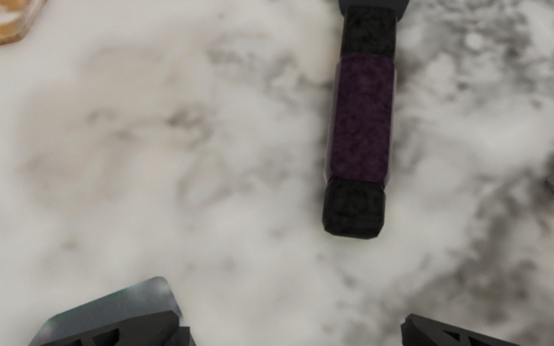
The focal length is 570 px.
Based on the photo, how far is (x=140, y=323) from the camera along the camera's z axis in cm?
11.3

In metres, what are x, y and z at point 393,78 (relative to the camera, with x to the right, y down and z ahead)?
(0.037, -0.030, 0.182)

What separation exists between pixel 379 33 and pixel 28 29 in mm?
124

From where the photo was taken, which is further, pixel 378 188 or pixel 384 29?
pixel 384 29

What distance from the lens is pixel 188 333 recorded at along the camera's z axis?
124mm

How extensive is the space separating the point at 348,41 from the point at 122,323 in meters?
0.119

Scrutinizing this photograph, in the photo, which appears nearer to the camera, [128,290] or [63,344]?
[63,344]

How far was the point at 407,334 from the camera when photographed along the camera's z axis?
4.56 inches

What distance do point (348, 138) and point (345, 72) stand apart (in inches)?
0.95

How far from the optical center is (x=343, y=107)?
17.7 cm

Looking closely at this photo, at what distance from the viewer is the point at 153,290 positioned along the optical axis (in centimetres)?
17.0

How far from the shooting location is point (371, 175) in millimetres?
168

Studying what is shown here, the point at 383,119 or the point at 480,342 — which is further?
the point at 383,119

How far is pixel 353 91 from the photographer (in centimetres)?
17.8

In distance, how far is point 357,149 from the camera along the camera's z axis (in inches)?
6.71

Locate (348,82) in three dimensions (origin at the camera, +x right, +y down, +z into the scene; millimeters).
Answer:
(22, -29, 180)

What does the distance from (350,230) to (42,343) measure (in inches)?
3.73
